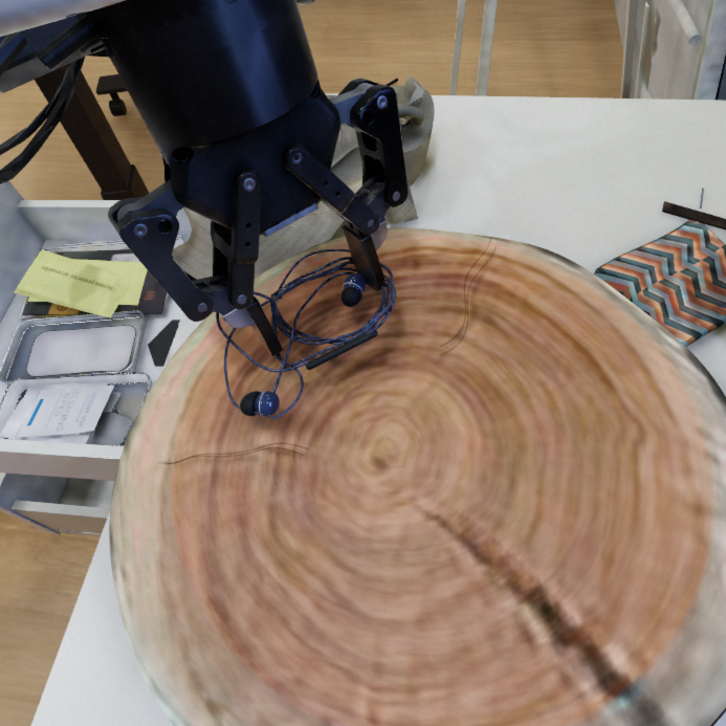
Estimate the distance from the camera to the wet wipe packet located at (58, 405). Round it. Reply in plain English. Seen from the camera, the wet wipe packet located at (58, 405) lies at a depth of 56 centimetres.
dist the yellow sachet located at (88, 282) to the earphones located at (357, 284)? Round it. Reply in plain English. A straight line from the yellow sachet located at (88, 282) to the earphones located at (357, 284) would be 45 centimetres long.
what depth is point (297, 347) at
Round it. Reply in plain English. The estimated depth of point (297, 347) from the camera is 34 centimetres.
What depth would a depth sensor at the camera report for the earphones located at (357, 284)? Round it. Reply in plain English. The earphones located at (357, 284) are at a depth of 32 centimetres.
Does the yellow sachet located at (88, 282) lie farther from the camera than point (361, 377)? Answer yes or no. yes
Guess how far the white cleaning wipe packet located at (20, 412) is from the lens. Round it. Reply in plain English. Relative to the camera, the white cleaning wipe packet located at (20, 412) sits at a depth of 57 centimetres.
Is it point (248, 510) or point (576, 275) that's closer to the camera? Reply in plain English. The nearer to the camera, of point (248, 510) and point (576, 275), is point (248, 510).
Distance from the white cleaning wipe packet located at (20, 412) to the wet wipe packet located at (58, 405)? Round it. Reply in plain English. The wet wipe packet located at (58, 405) and the white cleaning wipe packet located at (20, 412) are 4 centimetres apart.
